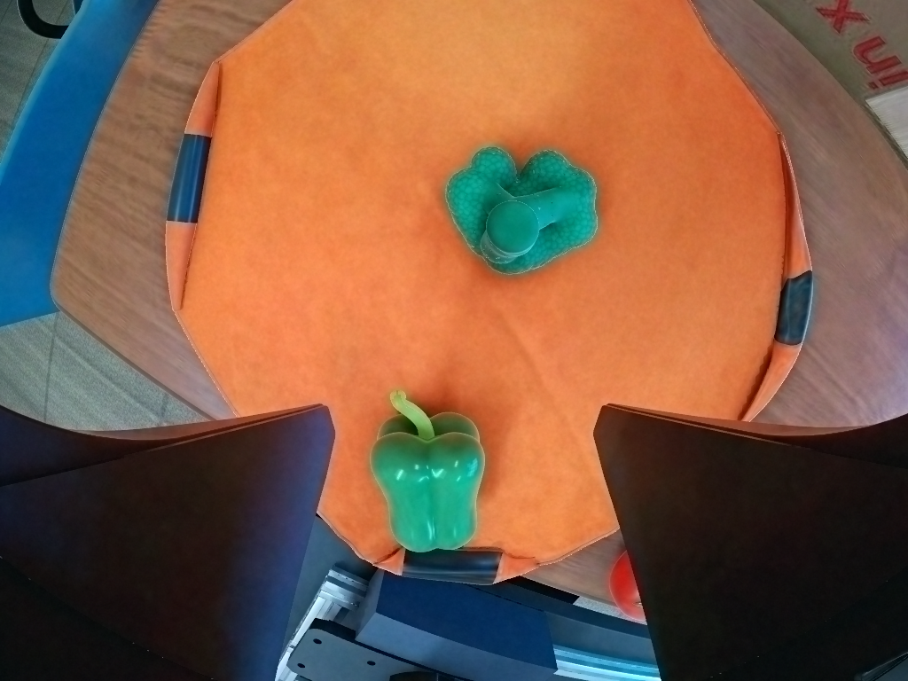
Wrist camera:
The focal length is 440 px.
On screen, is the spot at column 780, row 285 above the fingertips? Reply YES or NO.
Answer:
YES.
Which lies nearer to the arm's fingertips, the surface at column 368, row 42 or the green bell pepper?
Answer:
green bell pepper
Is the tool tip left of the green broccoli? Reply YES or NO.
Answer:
YES.
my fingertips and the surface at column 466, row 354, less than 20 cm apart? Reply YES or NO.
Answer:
YES.
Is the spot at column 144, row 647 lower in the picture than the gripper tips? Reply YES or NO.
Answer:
YES.
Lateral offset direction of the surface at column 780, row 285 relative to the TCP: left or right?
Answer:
right
